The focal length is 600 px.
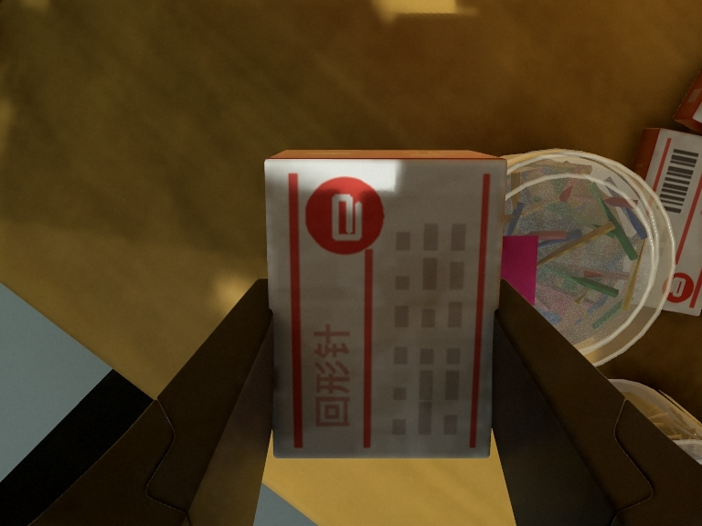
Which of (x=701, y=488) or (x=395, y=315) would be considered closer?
(x=701, y=488)

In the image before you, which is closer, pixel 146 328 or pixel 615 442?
pixel 615 442

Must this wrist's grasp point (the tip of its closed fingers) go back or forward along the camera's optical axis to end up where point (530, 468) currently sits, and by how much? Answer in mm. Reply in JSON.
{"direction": "back", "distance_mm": 25}

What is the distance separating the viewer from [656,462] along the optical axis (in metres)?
0.070

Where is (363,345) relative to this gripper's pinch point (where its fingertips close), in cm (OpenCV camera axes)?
(-0.2, 0.7, -1.3)

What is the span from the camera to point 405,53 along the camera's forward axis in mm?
173

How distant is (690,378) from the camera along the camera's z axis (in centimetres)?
19.5

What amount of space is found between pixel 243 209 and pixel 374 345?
0.095 metres

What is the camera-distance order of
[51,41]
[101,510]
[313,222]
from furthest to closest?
[51,41]
[313,222]
[101,510]

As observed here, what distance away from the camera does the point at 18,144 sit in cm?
17.9

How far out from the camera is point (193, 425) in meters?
0.076

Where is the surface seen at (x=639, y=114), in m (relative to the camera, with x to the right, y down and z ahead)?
(0.085, -0.044, 0.177)

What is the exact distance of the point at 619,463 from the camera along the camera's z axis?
0.070 m

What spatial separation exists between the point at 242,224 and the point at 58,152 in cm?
5.8

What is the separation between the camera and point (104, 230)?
185 millimetres

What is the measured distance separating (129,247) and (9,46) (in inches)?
2.59

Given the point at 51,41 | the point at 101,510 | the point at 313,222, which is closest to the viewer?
the point at 101,510

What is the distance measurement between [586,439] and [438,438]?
0.035m

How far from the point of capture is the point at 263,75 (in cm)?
17.5

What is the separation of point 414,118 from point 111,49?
0.090 meters

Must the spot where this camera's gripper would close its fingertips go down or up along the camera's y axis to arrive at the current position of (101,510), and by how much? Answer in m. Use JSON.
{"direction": "down", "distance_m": 0.020}

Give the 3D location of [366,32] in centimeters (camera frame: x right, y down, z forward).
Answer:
(0.5, -6.6, 17.2)

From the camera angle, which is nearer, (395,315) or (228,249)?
(395,315)

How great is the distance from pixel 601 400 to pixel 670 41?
0.137 m

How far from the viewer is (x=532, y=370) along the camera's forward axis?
0.085 meters

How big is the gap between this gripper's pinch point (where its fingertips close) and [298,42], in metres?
0.094

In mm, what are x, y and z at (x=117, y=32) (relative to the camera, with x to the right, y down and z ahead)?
(-67, -66, 172)
